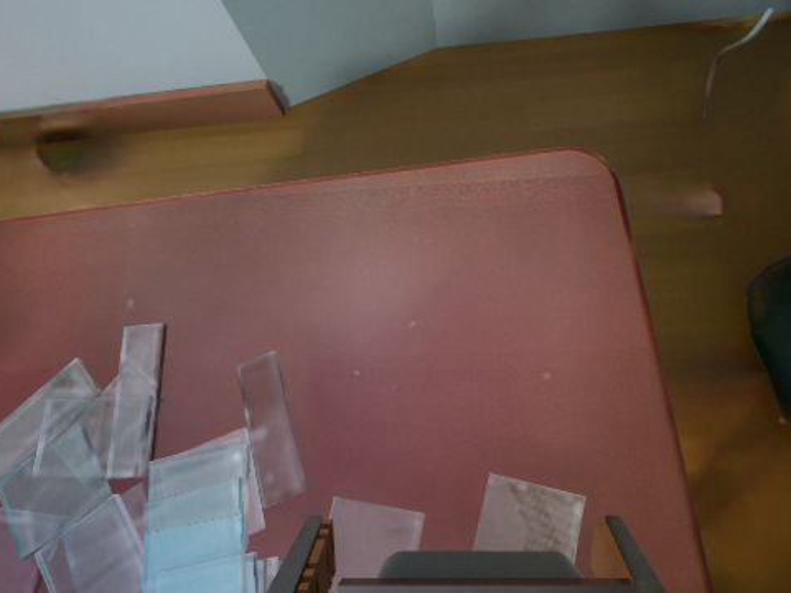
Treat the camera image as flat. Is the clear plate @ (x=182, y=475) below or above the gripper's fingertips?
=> above
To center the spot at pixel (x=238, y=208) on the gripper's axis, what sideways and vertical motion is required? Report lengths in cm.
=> left by 13.9 centimetres, up by 8.1 centimetres
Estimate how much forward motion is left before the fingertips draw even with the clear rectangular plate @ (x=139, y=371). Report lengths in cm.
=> 15.5 centimetres
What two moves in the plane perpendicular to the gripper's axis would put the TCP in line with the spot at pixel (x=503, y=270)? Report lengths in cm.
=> right by 2.8 centimetres, up by 4.5 centimetres
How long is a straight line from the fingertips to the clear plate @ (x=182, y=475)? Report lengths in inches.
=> 7.6 inches
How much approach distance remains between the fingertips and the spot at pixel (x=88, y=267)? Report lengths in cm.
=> 19.7 centimetres
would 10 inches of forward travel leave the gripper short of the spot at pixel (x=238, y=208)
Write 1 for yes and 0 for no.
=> 0
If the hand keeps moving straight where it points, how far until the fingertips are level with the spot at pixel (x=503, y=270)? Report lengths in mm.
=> 178 millimetres
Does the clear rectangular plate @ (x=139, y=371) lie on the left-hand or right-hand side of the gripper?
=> left
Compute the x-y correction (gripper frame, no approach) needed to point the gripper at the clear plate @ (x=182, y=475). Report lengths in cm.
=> left by 14.3 centimetres, down by 5.3 centimetres
